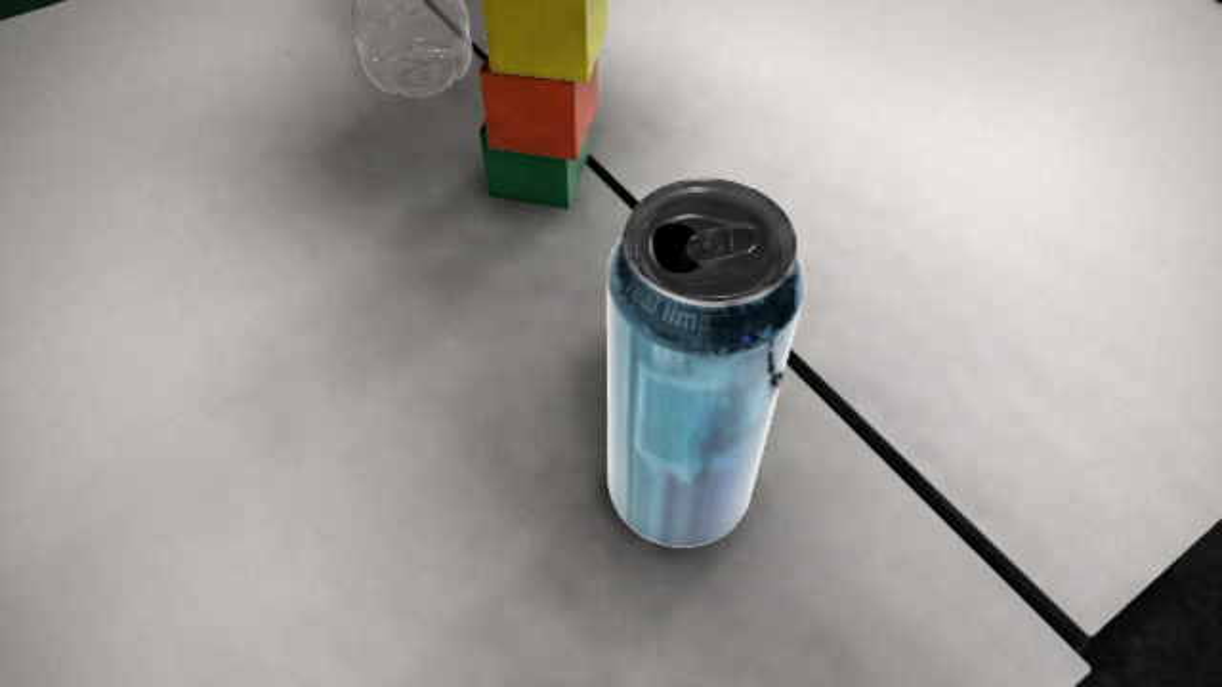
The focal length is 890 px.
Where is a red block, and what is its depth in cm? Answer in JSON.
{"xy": [522, 107], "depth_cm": 45.4}
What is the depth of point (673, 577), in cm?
38.5
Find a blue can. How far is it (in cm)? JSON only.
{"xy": [737, 277], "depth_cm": 27.3}
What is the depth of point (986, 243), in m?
0.507
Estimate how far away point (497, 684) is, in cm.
35.8
